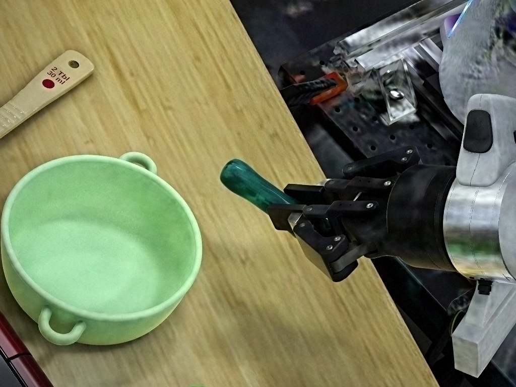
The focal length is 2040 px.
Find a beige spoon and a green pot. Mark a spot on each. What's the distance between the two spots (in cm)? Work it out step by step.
Beige spoon: at (59, 84), depth ≈ 168.9 cm
Green pot: at (64, 262), depth ≈ 159.0 cm
Gap across the image ≈ 14.5 cm
Depth gap = 168.9 − 159.0 = 9.9 cm
Distance = √(gap across the image² + depth gap²) = √(14.5² + 9.9²) = 17.6 cm
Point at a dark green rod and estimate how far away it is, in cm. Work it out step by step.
Pixel: (244, 180)
Opposite edges: (251, 203), (267, 180)
Size in the image = √((267 − 251)² + (203 − 180)²) = 28 px
True size ≈ 2.1 cm
Distance = focal length × true size ÷ size in the image = 2040 × 2.1 ÷ 28 = 153.0 cm
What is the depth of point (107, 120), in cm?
169.2
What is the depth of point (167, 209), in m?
1.606
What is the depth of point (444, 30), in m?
1.880
